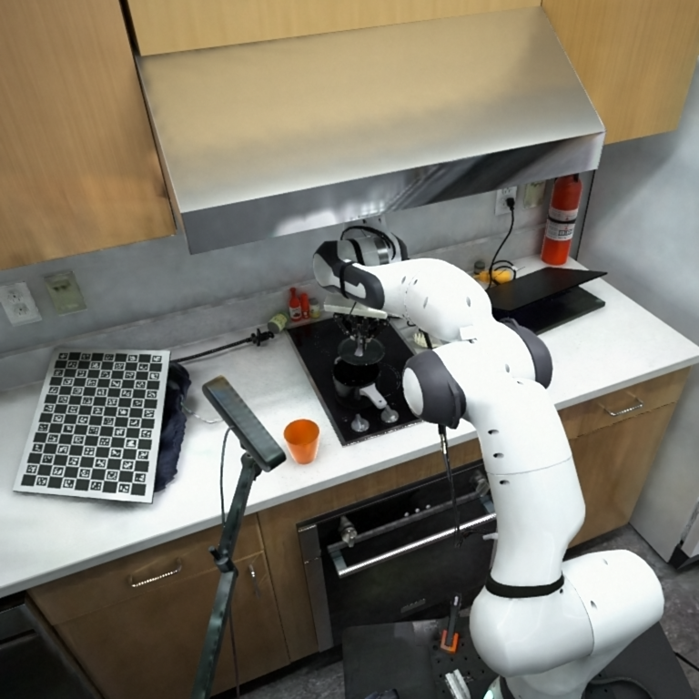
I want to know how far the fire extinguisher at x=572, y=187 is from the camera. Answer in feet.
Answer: 5.7
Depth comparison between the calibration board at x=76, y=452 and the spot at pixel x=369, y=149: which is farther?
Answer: calibration board at x=76, y=452
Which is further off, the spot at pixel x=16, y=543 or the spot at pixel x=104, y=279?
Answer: spot at pixel x=104, y=279
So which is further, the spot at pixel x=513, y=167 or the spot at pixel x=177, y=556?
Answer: spot at pixel x=177, y=556
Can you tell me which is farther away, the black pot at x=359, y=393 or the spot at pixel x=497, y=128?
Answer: black pot at x=359, y=393
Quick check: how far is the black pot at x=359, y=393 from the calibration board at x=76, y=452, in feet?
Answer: 2.1
